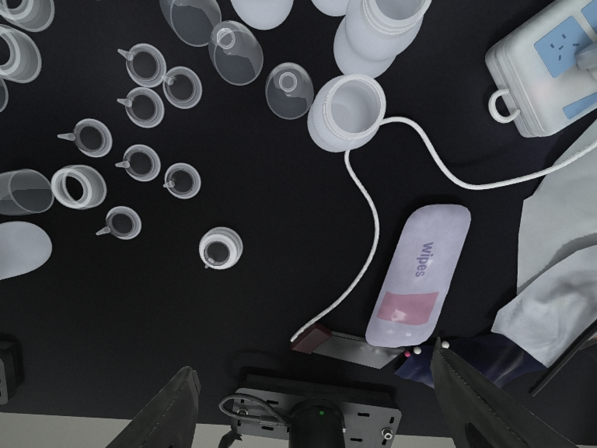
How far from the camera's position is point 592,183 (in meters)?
0.265

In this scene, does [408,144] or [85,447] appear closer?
[408,144]

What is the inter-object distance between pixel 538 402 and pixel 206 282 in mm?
446

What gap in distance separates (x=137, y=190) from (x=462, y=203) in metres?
0.337

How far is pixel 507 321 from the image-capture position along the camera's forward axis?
0.987 feet

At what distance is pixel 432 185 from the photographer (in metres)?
0.278

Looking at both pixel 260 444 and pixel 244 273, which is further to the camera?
pixel 260 444

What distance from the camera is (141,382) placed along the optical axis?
34.2 centimetres

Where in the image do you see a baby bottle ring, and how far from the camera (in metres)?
(17, 66), 0.234 metres

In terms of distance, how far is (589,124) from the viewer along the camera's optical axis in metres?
0.263

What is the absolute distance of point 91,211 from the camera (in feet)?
0.936

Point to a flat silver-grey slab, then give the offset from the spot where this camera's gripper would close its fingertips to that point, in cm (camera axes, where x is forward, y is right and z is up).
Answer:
(368, 353), offset (22.9, 7.8, -10.3)

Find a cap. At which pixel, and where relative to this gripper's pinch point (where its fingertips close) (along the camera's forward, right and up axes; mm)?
(231,50), offset (115, -57, 182)

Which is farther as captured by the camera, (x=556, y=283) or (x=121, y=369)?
(x=121, y=369)

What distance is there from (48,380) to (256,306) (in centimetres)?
28.5

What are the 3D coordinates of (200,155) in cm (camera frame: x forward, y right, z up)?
(27.1, -9.8, 6.8)

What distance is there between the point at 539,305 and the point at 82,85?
0.509 metres

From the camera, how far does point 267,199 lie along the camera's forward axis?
0.282 metres

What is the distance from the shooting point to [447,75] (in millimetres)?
252

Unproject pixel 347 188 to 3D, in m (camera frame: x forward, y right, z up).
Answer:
(0.279, 0.051, 0.036)
